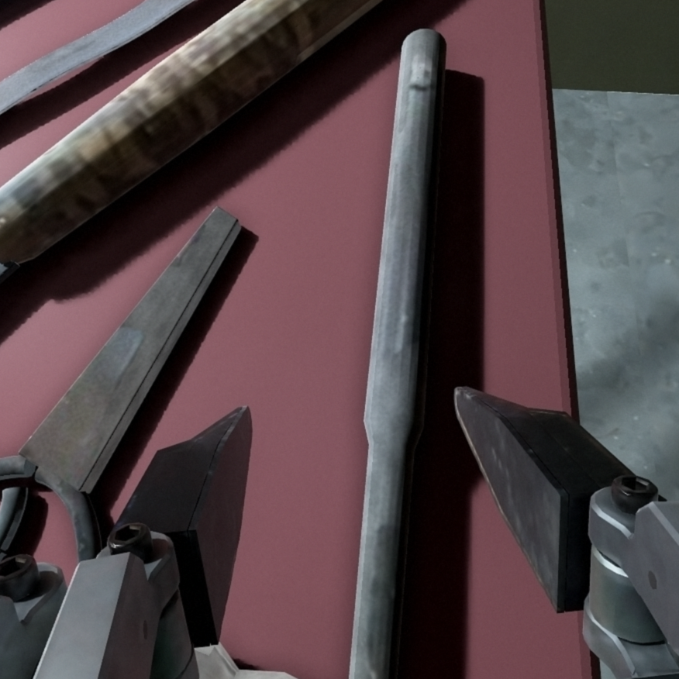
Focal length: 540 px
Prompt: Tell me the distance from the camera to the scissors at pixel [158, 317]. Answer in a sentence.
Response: Relative to the camera, the scissors at pixel [158, 317] sit at a depth of 24.2 cm.

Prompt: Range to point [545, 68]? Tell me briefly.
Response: The distance between the lens and point [545, 68] is 30.1 cm.

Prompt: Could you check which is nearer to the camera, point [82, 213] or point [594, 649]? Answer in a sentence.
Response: Of point [82, 213] and point [594, 649], the one in front from the camera's view is point [594, 649].

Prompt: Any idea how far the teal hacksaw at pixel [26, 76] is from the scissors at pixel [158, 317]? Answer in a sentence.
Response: The 3D distance between the teal hacksaw at pixel [26, 76] and the scissors at pixel [158, 317] comes to 16.8 cm.

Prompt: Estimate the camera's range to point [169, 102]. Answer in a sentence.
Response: From where the picture was taken, point [169, 102] is about 25.8 cm away.

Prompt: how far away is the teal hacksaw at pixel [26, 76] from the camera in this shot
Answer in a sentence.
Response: The depth of the teal hacksaw at pixel [26, 76] is 29.3 cm.

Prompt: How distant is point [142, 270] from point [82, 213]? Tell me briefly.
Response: The straight-line distance between point [82, 213] and point [142, 270] is 3.8 cm.

